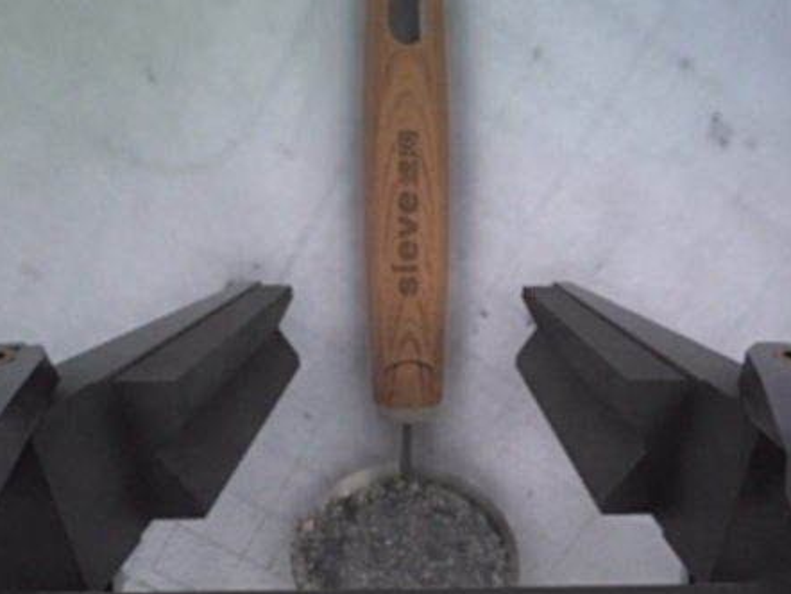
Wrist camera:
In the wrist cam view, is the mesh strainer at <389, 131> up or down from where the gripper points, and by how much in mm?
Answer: up 45 mm
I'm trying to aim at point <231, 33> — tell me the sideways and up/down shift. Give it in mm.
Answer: left 45 mm, then up 70 mm
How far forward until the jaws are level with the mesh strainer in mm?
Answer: roughly 7 mm
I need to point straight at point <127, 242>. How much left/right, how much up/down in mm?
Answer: left 79 mm, then up 18 mm
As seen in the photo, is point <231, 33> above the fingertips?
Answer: yes
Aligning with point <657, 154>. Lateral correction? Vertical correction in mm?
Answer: right 70 mm, then up 41 mm
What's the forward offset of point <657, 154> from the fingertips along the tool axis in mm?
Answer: roughly 24 mm
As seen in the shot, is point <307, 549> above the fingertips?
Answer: no
